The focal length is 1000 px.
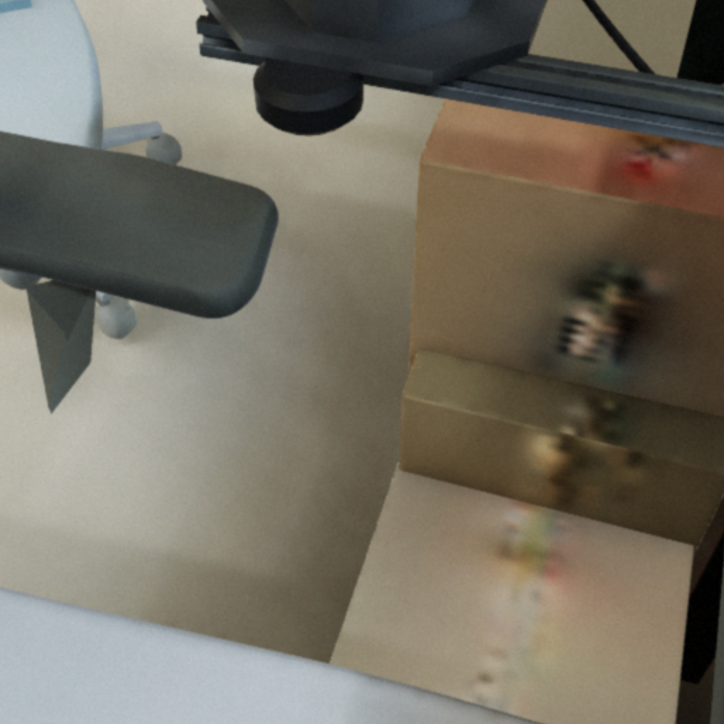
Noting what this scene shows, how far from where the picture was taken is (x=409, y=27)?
0.47 m

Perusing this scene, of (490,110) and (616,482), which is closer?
(490,110)

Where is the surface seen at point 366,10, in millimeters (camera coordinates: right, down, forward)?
(2, -160, 453)

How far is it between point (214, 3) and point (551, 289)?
313 millimetres

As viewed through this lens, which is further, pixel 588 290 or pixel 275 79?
pixel 588 290

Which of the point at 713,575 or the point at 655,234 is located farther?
the point at 713,575

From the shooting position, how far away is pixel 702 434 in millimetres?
721

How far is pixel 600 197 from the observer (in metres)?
0.62

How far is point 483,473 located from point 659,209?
0.879ft

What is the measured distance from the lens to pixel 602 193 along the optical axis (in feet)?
2.03

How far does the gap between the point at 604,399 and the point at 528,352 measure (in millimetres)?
65

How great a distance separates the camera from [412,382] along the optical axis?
753 mm

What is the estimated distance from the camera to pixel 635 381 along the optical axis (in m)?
0.73

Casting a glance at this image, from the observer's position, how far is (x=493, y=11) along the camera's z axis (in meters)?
0.48

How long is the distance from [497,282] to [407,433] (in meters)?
0.15

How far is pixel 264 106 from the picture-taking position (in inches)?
18.15

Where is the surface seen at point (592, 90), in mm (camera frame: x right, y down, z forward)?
(105, -123, 455)
